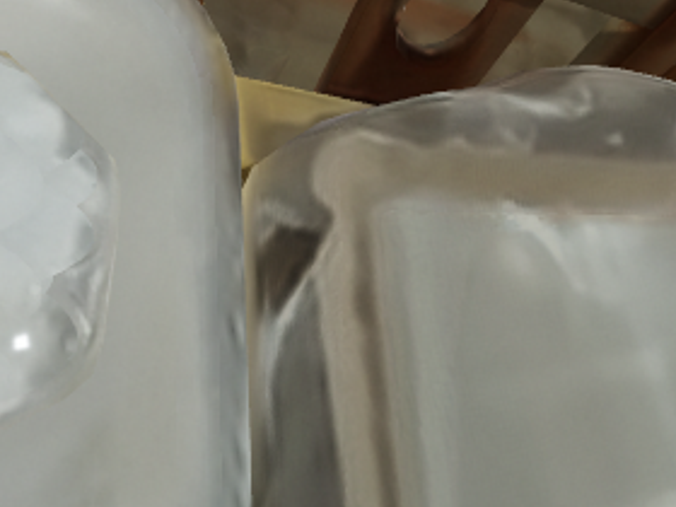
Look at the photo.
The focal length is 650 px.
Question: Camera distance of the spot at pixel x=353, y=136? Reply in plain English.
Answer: Looks like 15 cm.

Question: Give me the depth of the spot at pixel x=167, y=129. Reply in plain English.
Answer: About 15 cm.

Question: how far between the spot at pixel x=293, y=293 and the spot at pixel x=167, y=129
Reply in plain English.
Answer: Best guess: 4 cm.

